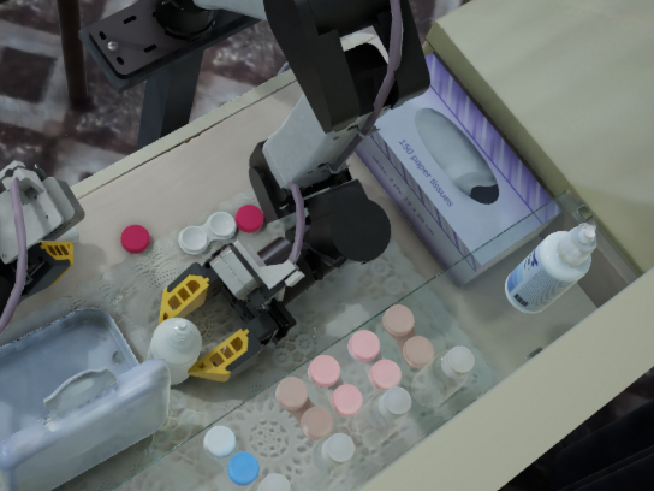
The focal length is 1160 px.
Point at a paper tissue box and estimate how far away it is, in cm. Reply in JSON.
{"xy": [449, 138], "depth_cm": 116.0}
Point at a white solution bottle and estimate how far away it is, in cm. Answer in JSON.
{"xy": [530, 287], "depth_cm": 100.7}
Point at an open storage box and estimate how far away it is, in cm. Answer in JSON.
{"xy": [87, 409], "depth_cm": 90.9}
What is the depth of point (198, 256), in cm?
113.3
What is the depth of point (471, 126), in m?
1.168
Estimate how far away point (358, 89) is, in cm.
90.7
